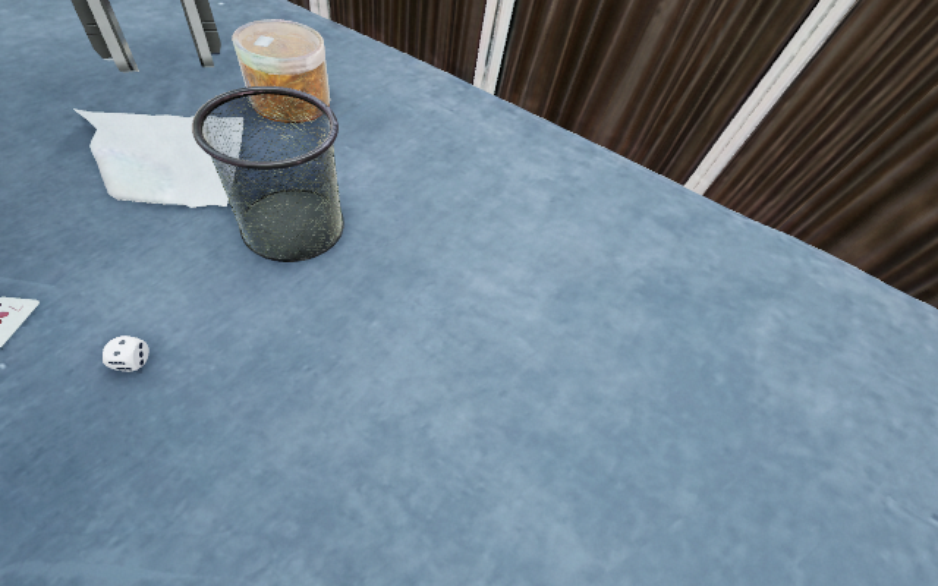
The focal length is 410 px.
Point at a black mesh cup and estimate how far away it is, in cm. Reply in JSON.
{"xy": [274, 148], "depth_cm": 32.7}
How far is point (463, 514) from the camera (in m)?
0.243
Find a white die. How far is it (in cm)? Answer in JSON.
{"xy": [120, 349], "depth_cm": 24.8}
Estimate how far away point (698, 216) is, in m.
0.447
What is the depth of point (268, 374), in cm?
27.1
